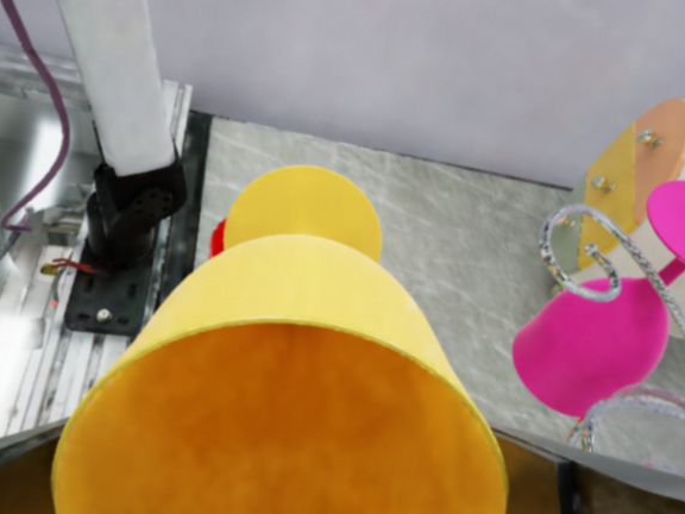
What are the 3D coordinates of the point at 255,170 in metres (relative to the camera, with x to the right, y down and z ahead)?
(-0.115, -0.114, 0.689)

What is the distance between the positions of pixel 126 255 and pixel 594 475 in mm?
500

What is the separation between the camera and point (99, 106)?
370 mm

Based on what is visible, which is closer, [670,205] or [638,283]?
[670,205]

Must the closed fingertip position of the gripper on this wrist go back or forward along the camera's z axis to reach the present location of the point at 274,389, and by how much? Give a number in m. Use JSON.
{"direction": "forward", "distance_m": 0.064}

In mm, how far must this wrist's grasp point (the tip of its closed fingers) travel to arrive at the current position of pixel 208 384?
59

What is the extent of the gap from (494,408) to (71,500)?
558 millimetres

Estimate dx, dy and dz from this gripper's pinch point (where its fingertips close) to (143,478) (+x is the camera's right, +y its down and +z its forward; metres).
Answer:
(-0.035, 0.021, 0.009)

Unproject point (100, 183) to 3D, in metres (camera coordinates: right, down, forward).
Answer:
(-0.230, -0.070, 0.487)

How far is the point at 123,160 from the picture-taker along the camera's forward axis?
1.342 ft

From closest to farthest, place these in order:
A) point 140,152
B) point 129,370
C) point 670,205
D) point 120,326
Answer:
point 129,370 < point 670,205 < point 140,152 < point 120,326

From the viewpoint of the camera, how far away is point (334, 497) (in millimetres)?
150

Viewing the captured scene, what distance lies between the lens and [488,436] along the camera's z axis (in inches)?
3.58

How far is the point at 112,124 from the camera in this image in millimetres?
385

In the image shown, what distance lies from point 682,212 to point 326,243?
0.850ft

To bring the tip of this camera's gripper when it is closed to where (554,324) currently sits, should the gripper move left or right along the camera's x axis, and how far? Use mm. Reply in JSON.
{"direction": "right", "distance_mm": 160}

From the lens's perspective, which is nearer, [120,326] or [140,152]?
[140,152]

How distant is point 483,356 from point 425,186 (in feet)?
0.893

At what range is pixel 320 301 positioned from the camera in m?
0.091

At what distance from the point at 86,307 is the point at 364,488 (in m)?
0.420

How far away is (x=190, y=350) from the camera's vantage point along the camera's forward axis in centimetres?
16.1

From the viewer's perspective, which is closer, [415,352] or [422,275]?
[415,352]

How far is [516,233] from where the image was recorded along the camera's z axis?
31.23 inches

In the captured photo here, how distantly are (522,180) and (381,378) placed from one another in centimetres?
81.8

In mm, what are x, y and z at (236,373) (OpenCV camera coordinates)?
(-36, 39, 176)

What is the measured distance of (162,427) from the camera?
0.141 meters

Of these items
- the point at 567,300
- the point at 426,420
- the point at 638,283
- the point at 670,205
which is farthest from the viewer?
the point at 567,300
